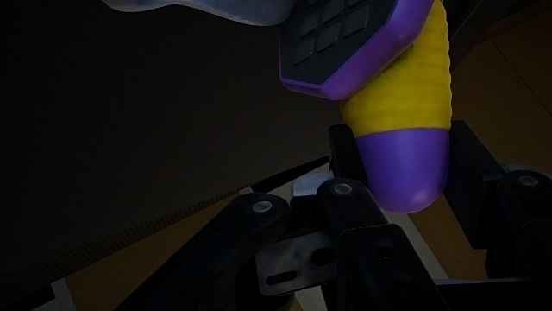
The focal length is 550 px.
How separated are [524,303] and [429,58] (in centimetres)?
8.1

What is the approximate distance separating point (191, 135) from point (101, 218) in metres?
0.12

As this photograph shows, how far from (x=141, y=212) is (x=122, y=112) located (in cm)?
18.2

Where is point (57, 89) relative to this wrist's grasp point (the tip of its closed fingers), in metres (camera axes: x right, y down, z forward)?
(-0.157, -0.036, 0.135)

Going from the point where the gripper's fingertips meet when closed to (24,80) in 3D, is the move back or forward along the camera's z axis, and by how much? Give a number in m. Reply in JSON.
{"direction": "forward", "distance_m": 0.116}

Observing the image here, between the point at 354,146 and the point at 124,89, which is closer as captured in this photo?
the point at 354,146

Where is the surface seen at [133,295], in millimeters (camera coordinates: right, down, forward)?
(-25, 24, 95)

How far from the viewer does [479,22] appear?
53.0 cm

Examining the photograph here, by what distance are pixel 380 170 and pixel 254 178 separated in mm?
442

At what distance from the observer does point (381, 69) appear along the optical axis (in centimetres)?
15.0

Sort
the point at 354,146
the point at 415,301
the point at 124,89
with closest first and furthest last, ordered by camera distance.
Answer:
1. the point at 415,301
2. the point at 354,146
3. the point at 124,89

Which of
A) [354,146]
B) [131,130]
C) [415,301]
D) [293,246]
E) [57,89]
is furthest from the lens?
[131,130]

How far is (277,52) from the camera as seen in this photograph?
390 mm

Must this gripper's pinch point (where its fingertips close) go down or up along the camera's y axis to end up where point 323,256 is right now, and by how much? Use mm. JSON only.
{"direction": "down", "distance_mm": 23}

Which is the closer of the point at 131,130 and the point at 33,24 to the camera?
the point at 33,24

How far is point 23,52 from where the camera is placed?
0.884 feet

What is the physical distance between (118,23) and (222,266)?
0.706ft

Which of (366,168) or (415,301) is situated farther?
(366,168)

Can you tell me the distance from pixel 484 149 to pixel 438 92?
21 mm

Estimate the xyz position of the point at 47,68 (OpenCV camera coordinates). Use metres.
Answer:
(-0.119, -0.045, 0.287)

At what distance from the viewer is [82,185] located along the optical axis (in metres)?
0.41

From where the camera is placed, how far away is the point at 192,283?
9.7cm

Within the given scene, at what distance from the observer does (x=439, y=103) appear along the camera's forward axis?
0.505 feet

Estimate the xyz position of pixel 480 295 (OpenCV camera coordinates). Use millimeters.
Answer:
(35, 24, 95)

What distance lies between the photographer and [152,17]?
0.965 ft

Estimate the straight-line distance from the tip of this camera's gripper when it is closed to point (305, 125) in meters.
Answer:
0.37

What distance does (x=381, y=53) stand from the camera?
0.463ft
